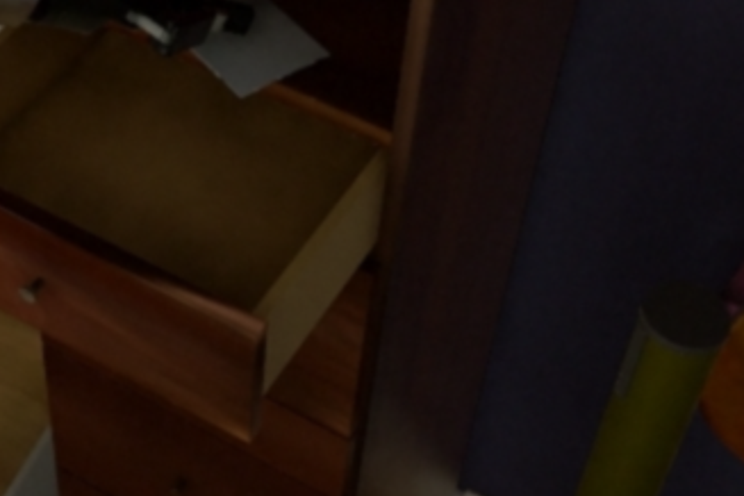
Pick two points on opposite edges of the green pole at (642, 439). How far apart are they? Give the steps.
Physical span ≈ 6.3 cm
Edges: (600, 425), (677, 451)
Span in pixels = √((677 - 600)² + (451 - 425)²) = 81 px
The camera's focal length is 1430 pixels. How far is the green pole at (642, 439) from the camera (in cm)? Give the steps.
Depth = focal length × physical span / span in pixels = 1430 × 6.3 / 81 = 111.2 cm
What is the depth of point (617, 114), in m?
1.456
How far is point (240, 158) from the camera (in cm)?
118.6
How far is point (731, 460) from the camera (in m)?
1.679
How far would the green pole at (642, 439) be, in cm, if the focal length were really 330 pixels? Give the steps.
Depth = focal length × physical span / span in pixels = 330 × 6.3 / 81 = 25.7 cm
